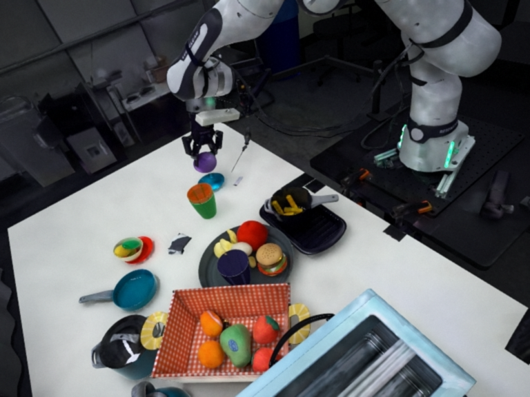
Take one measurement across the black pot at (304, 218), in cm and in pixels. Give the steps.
True size ~ 11.0 cm
Edge pixels: (287, 186), (312, 215)
Apparent size = sqrt((312 - 287)**2 + (215 - 186)**2) = 38 px
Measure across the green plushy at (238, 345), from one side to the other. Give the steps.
True size ~ 6.0 cm
Edge pixels: (220, 346), (250, 345)
Apparent size = sqrt((250 - 220)**2 + (346 - 345)**2) = 30 px
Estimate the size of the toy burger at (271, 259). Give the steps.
True size ~ 8.1 cm
Edge pixels: (268, 243), (274, 275)
Apparent size = sqrt((274 - 268)**2 + (275 - 243)**2) = 33 px
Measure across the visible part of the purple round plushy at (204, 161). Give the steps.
True size ~ 6.9 cm
Edge pixels: (204, 151), (204, 172)
Apparent size = 172 - 151 = 21 px
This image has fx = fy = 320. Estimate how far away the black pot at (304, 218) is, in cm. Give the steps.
Depth = focal length * true size / apparent size = 320 * 11.0 / 38 = 92.6 cm
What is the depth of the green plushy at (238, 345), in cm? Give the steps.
Depth = focal length * true size / apparent size = 320 * 6.0 / 30 = 64.0 cm
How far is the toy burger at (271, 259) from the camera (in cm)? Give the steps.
Depth = focal length * true size / apparent size = 320 * 8.1 / 33 = 78.5 cm
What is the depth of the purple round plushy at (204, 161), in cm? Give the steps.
Depth = focal length * true size / apparent size = 320 * 6.9 / 21 = 105.1 cm
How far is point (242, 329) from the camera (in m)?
0.68
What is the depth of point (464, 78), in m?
1.30
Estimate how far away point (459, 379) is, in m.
0.42
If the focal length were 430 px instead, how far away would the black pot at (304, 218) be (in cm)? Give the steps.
Depth = focal length * true size / apparent size = 430 * 11.0 / 38 = 124.5 cm
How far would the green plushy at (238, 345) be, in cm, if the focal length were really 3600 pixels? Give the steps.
Depth = focal length * true size / apparent size = 3600 * 6.0 / 30 = 720.0 cm
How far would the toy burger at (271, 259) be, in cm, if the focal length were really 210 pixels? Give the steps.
Depth = focal length * true size / apparent size = 210 * 8.1 / 33 = 51.5 cm
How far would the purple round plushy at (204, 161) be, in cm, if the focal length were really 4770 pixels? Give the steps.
Depth = focal length * true size / apparent size = 4770 * 6.9 / 21 = 1567.3 cm
